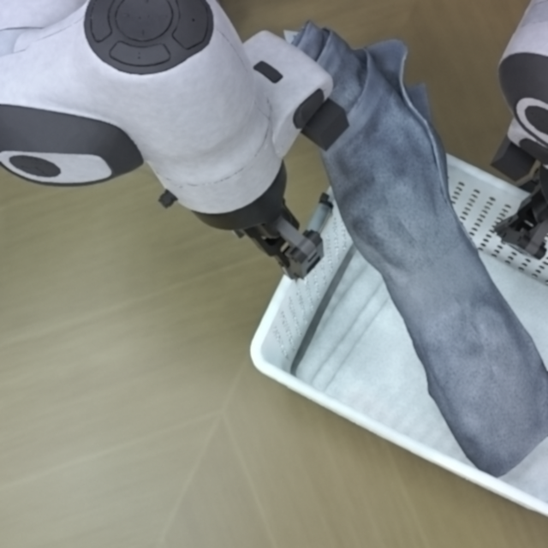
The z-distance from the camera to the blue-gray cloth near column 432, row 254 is 3.5 feet.
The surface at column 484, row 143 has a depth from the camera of 4.5 feet.
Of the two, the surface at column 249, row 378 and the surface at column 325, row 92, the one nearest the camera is the surface at column 325, row 92.
